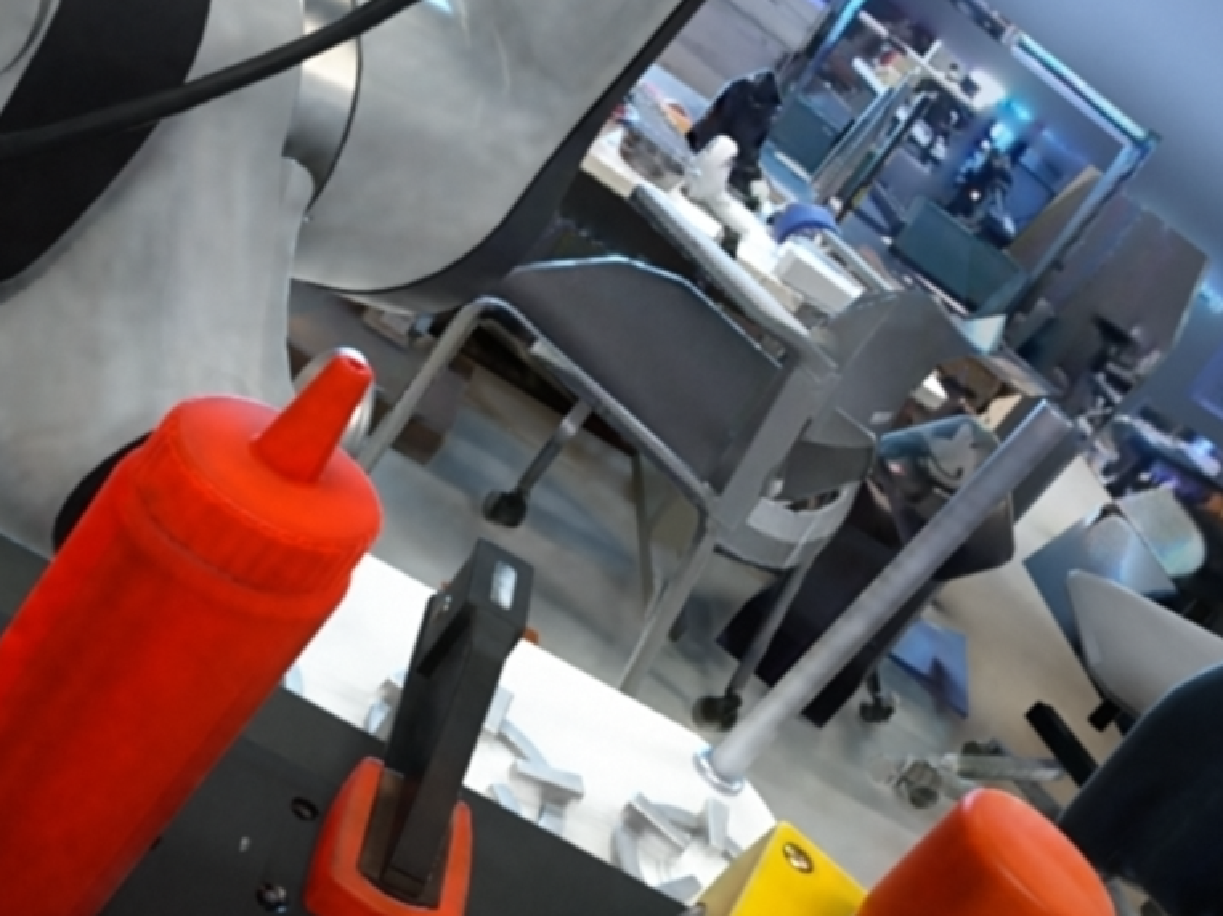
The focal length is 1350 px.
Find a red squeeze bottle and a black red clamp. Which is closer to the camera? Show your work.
Red squeeze bottle: pixel (142, 703), depth ≈ 17.7 cm
Black red clamp: pixel (389, 908), depth ≈ 24.9 cm
Comparison: 17.7 < 24.9
Answer: red squeeze bottle
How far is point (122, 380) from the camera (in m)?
0.320
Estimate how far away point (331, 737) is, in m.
0.312
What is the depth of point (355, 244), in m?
0.381
